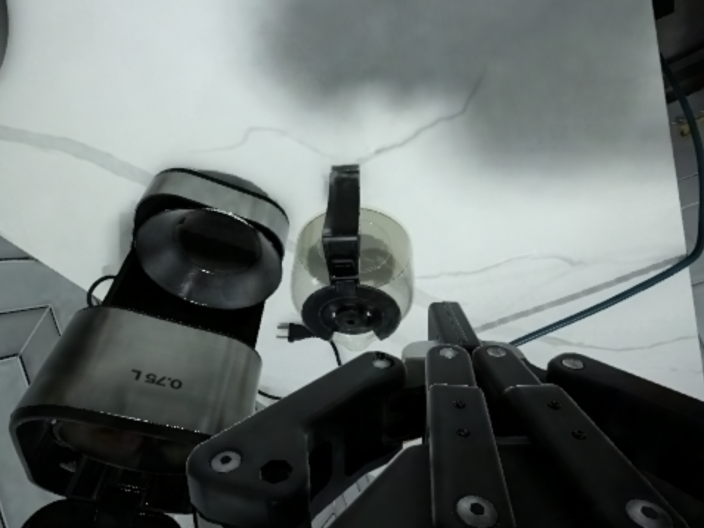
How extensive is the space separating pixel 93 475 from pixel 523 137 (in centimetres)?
46.5

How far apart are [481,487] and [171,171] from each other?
0.42 metres

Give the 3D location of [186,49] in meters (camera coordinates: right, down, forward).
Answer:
(-0.128, -0.166, 0.355)

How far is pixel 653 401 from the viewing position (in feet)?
0.33

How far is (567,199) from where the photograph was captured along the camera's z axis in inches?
17.47

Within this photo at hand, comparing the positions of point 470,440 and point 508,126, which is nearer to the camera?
point 470,440

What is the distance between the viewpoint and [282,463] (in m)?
0.08

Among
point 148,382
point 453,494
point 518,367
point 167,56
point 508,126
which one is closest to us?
point 453,494

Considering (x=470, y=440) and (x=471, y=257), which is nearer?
(x=470, y=440)

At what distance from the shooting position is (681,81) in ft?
4.12

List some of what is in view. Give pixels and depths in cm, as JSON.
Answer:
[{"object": "dark blue cable", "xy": [697, 143], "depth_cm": 57.0}, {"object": "glass coffee pot", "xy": [360, 254], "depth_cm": 40.2}]

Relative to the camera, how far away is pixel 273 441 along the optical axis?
3.47 inches

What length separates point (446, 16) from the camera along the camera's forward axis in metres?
0.33

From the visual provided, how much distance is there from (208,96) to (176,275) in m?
0.17

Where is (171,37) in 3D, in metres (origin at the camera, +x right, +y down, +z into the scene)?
(-0.137, -0.172, 0.349)

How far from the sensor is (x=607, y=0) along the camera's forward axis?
12.63 inches

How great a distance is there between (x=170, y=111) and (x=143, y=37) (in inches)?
2.35

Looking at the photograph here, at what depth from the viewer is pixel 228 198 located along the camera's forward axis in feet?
1.39
